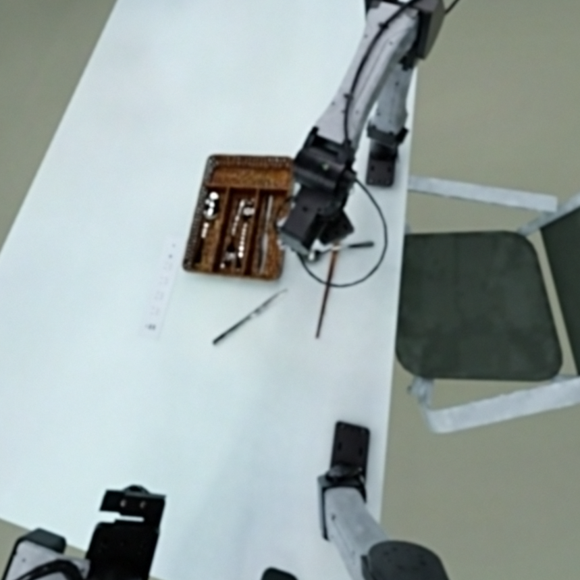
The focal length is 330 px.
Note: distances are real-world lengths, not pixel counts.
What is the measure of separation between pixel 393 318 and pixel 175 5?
1.302 meters

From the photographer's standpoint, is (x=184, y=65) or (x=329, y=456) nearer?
(x=329, y=456)

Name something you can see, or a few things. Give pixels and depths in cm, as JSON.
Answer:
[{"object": "brown wicker cutlery tray", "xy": [224, 181], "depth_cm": 86.8}]

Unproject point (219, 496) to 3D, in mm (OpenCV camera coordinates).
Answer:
(-146, 413, 721)

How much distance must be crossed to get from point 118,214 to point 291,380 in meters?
0.652

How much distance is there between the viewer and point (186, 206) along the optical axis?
34.23 inches

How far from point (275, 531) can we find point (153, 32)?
4.857 feet

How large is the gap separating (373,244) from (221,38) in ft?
2.845

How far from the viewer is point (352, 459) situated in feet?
2.254

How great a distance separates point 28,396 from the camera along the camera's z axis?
80.6cm

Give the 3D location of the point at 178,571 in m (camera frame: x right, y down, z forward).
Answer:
(-0.220, 0.539, 0.703)

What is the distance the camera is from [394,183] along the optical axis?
819 millimetres

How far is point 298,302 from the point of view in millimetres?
784

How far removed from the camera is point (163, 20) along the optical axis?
103.7 centimetres

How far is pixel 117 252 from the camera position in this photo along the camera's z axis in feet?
2.828

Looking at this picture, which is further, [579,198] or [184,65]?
[184,65]

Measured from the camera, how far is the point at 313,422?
2.397 feet
